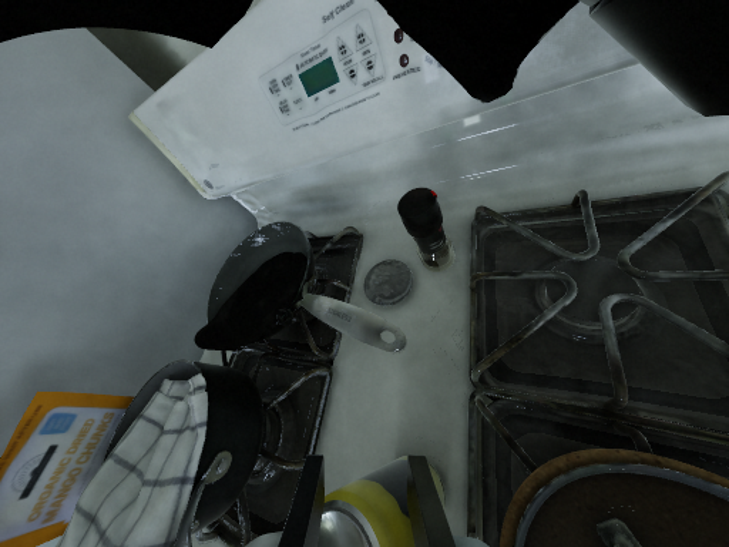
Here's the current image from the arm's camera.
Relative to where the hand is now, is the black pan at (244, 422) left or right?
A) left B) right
A) left
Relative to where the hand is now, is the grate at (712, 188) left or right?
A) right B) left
A) right
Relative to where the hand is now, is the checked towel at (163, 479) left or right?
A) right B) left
B) left
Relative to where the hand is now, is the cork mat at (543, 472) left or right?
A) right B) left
A) right
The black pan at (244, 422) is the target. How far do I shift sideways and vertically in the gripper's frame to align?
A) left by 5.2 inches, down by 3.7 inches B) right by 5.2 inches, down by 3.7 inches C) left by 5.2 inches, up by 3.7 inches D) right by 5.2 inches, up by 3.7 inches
A) left by 5.2 inches, down by 3.7 inches
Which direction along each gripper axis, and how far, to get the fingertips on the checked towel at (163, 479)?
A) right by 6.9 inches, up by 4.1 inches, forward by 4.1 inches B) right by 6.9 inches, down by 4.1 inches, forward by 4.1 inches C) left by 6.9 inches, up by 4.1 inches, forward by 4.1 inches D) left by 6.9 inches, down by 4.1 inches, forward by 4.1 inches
D) left by 6.9 inches, down by 4.1 inches, forward by 4.1 inches
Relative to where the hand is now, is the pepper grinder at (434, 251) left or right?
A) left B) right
B) right
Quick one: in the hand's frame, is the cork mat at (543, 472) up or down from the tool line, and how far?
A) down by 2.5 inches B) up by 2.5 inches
A) down by 2.5 inches
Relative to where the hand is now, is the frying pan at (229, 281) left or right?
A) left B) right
A) left
